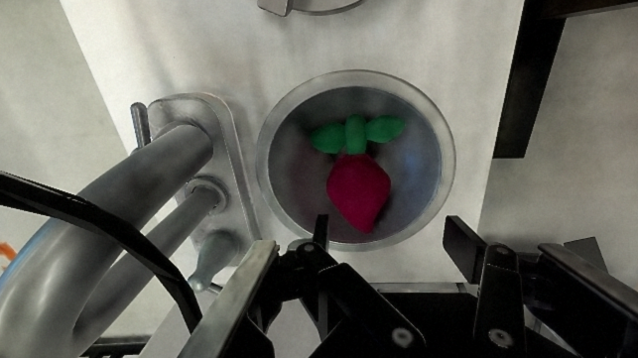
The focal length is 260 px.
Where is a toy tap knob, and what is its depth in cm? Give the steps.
Location: (209, 254)
Edges: (201, 292), (226, 233)
Apparent span = √((226 − 201)² + (292 − 233)²) = 64 px
Actual span ≈ 5.0 cm
Depth = focal length × actual span / apparent span = 260 × 5.0 / 64 = 20.3 cm
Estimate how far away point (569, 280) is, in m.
0.098
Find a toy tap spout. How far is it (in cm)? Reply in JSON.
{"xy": [77, 283], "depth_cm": 6.9}
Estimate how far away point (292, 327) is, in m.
0.235
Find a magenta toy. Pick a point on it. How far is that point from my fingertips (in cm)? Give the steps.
Where the fingertips would meet: at (385, 224), depth ≈ 17.0 cm
Magenta toy: at (372, 185), depth ≈ 22.9 cm
Ahead = object depth − fingertip depth = 22.9 − 17.0 = 5.9 cm
Right of the fingertips ≈ 0.1 cm
Down from the fingertips ≈ -2.2 cm
Total distance = √(ahead² + right² + down²) = √(5.9² + 0.1² + (-2.2)²) = 6.3 cm
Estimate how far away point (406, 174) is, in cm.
26.0
